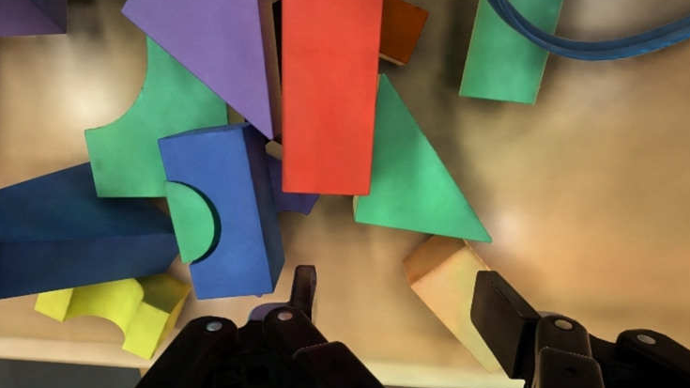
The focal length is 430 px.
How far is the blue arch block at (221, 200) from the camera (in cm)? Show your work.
Physical size ≈ 7.6 cm
Opposite edges: (208, 126), (238, 296)
Apparent size = √((238 − 208)² + (296 − 126)²) = 173 px
Depth = focal length × physical size / apparent size = 430 × 7.6 / 173 = 18.9 cm
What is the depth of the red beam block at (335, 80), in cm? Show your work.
Physical size ≈ 3.7 cm
Opposite edges: (281, 80), (377, 80)
Apparent size = 377 − 281 = 96 px
Depth = focal length × physical size / apparent size = 430 × 3.7 / 96 = 16.6 cm
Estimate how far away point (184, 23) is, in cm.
16.1
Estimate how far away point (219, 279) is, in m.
0.194
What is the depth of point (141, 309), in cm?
24.8
